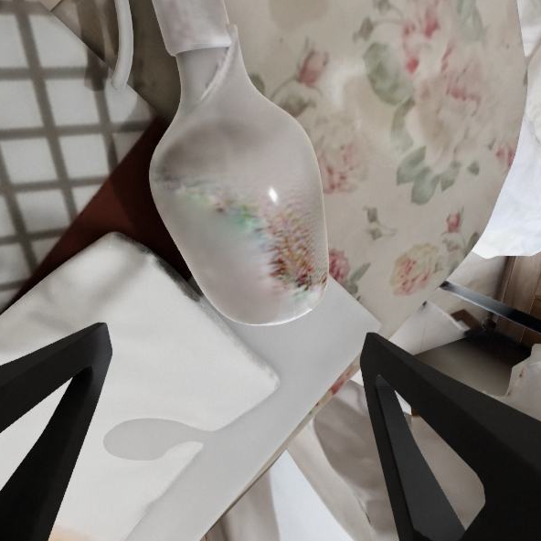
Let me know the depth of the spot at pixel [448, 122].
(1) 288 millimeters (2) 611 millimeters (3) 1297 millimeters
(1) 288 millimeters
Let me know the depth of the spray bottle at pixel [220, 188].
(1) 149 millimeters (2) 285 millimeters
(1) 149 millimeters
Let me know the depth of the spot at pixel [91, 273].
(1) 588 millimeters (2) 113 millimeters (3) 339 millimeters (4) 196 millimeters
(4) 196 millimeters
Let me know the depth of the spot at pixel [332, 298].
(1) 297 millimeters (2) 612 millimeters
(1) 297 millimeters
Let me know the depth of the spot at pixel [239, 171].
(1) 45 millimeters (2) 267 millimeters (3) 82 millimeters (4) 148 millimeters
(4) 148 millimeters
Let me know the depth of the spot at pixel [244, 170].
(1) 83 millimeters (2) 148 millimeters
(2) 148 millimeters
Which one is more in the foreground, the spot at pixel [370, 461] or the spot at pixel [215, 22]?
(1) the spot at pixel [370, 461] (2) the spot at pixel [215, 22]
(2) the spot at pixel [215, 22]
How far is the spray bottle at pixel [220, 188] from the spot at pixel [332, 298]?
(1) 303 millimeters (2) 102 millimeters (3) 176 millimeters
(3) 176 millimeters
